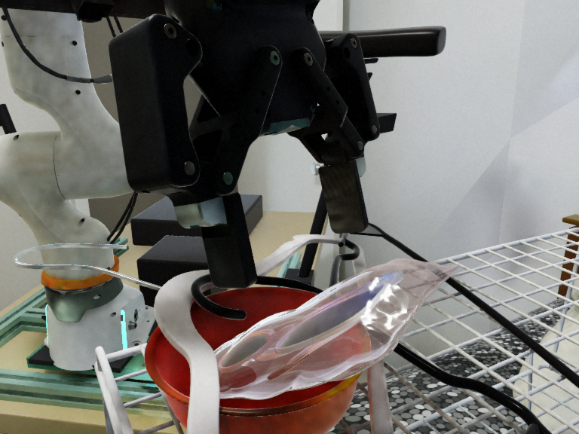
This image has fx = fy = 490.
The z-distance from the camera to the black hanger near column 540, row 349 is 32.9cm.
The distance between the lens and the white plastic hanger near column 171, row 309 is 28.3cm.
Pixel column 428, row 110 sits 176.9cm from the camera.
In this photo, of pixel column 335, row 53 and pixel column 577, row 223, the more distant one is pixel column 577, row 223.
